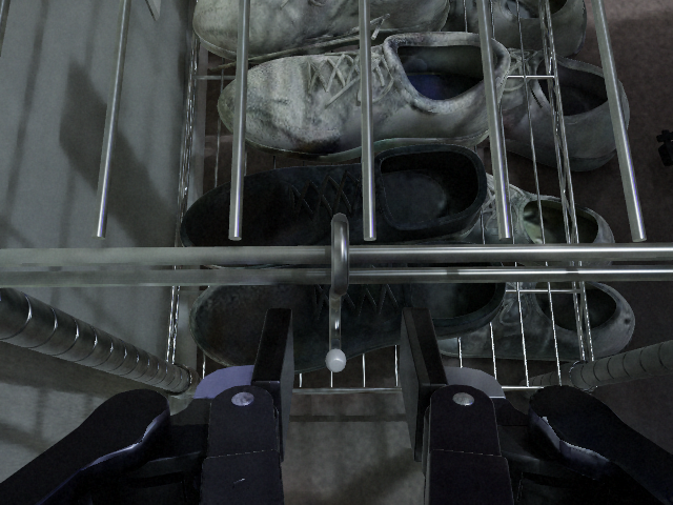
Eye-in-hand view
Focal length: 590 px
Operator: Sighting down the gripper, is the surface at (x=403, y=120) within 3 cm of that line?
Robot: No.
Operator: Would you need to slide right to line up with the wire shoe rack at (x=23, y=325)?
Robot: No.
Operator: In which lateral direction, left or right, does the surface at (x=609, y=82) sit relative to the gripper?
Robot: Right.
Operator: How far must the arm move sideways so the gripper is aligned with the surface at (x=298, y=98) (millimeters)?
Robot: Left by 40 mm.
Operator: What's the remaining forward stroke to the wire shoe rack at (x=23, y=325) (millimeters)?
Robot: Roughly 76 mm.
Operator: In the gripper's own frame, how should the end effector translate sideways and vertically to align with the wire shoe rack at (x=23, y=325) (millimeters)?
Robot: Left by 135 mm; down by 40 mm.
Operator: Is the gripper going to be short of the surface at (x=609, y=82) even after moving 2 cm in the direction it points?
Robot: No.
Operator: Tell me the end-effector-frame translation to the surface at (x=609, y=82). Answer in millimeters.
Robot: Right by 63 mm; up by 66 mm; forward by 6 mm.
